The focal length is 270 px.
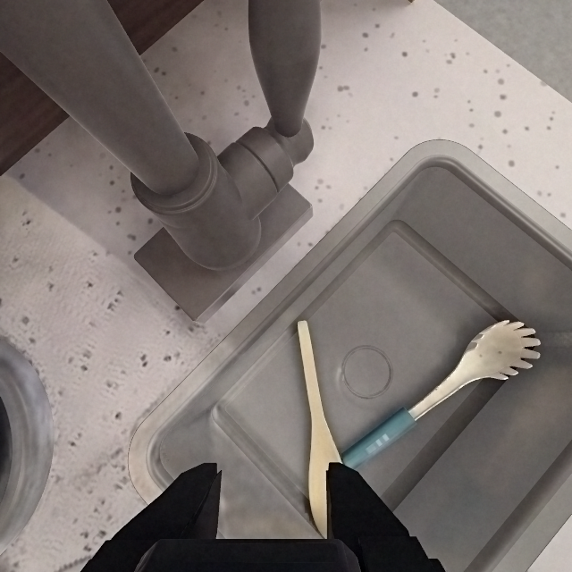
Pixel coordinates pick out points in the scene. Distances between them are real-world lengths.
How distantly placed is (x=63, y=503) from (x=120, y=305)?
108 mm

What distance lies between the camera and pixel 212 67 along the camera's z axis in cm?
17.5

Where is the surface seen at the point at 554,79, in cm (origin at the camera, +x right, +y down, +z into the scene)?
(82.8, -63.8, 82.5)

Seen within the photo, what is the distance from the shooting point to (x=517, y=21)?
85.5cm

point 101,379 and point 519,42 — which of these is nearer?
point 101,379

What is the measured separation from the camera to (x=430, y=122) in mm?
165

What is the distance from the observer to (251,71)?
17.4cm

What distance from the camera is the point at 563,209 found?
15.6 cm

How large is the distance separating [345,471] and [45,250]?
199 millimetres

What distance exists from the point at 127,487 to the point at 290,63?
203 mm

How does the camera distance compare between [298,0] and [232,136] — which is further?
[232,136]

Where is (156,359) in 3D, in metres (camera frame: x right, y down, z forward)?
(-0.073, 0.042, 0.151)

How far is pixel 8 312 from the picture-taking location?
0.16m

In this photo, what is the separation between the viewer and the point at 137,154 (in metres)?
0.06

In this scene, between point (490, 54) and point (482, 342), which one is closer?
point (490, 54)

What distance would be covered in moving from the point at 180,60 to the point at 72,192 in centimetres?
11.1

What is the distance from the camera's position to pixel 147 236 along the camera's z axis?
0.16 m
